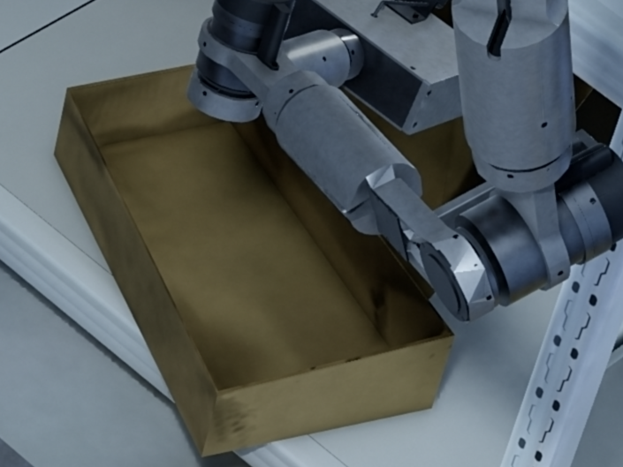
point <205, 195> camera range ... 3.38 metres.
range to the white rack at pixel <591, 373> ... 2.89 metres.
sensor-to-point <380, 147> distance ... 2.35 metres.
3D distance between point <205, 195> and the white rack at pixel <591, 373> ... 0.60 metres.
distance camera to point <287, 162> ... 3.38 metres.
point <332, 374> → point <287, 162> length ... 0.29 metres.
